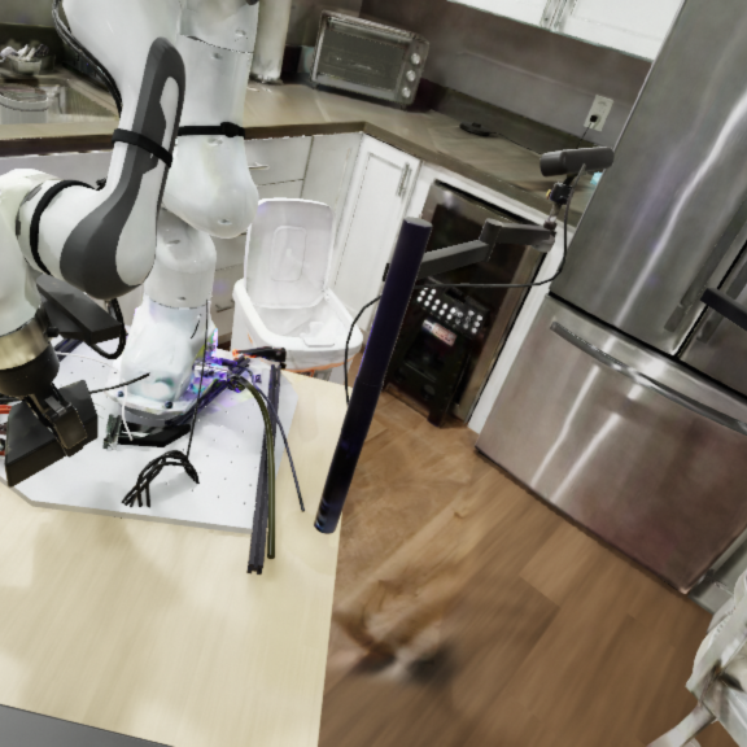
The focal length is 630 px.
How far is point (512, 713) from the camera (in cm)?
158.9
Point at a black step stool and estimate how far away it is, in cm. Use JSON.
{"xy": [435, 375], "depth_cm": 243.9}
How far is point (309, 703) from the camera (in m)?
0.74
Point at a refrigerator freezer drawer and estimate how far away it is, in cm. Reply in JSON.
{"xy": [593, 454], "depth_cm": 206.6}
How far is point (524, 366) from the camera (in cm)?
214.2
